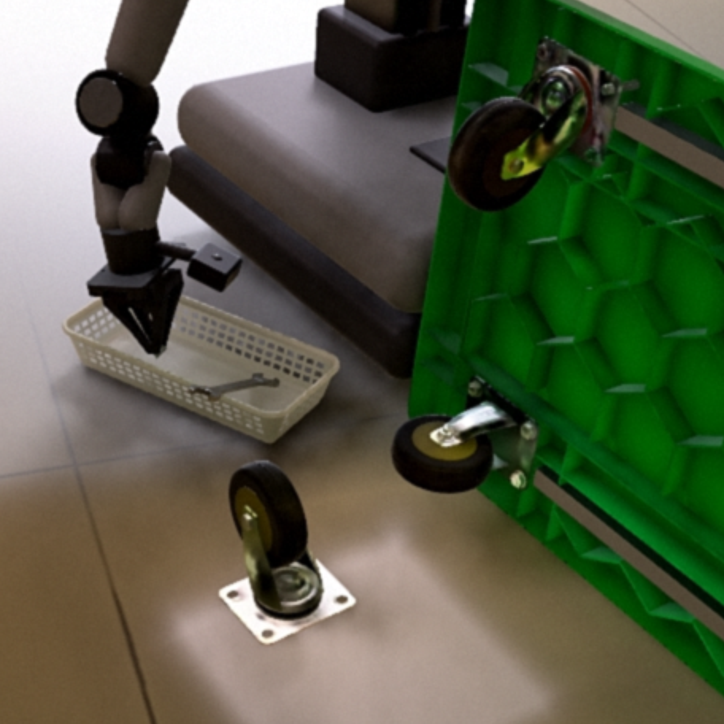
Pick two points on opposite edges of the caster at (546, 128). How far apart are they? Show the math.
Physical span ≈ 14.9 cm
Edge pixels: (474, 207), (603, 68)
Span in the image = √((603 − 474)² + (207 − 68)²) = 190 px
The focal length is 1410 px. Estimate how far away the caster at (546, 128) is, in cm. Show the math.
Depth = focal length × physical span ÷ span in the image = 1410 × 14.9 ÷ 190 = 110.6 cm
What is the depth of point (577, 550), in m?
1.283
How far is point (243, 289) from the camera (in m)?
1.646
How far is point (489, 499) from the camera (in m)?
1.366
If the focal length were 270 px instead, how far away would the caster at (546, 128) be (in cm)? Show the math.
Depth = focal length × physical span ÷ span in the image = 270 × 14.9 ÷ 190 = 21.2 cm
